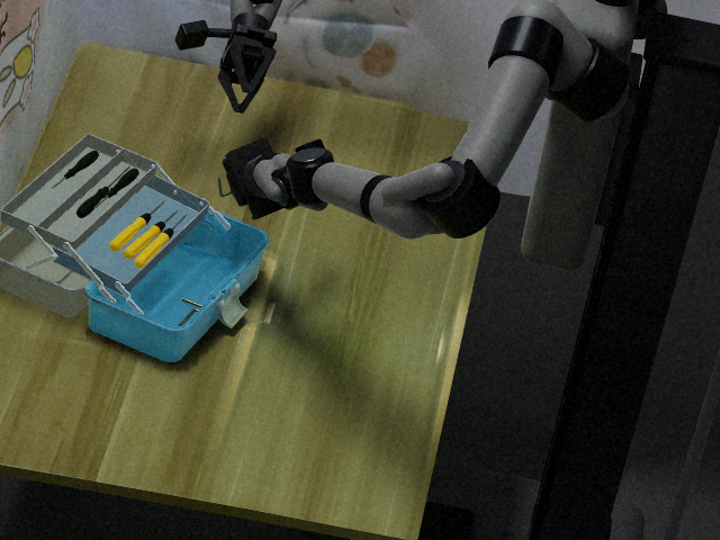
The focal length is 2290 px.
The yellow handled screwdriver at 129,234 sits 3.25 m from the camera.
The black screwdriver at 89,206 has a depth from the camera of 3.23 m.
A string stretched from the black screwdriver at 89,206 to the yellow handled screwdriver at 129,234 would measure 0.07 m.
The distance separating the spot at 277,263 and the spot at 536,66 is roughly 0.66 m.
